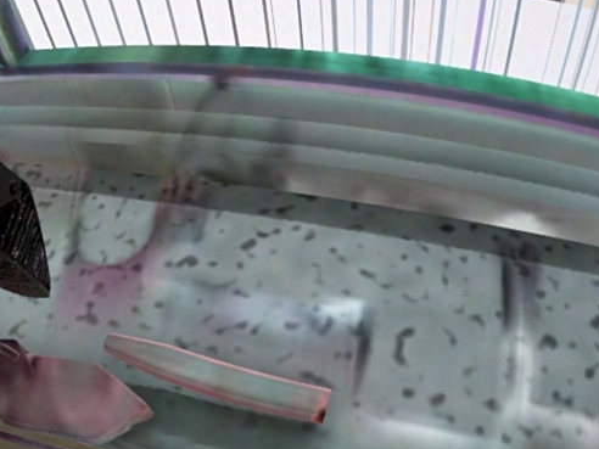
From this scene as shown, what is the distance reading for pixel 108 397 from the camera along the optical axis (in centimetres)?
17.1

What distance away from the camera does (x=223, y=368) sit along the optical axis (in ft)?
0.554

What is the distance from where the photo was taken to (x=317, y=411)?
6.33 inches

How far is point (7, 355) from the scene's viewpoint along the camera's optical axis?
177 mm

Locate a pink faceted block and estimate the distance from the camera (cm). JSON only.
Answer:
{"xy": [67, 409], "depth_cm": 16.9}

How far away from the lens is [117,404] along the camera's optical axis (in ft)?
0.555

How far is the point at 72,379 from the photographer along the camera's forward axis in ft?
0.574

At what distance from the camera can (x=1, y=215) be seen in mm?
135

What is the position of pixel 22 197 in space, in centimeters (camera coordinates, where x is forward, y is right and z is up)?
(14.5, -8.4, 1.0)

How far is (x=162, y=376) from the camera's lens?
0.170m
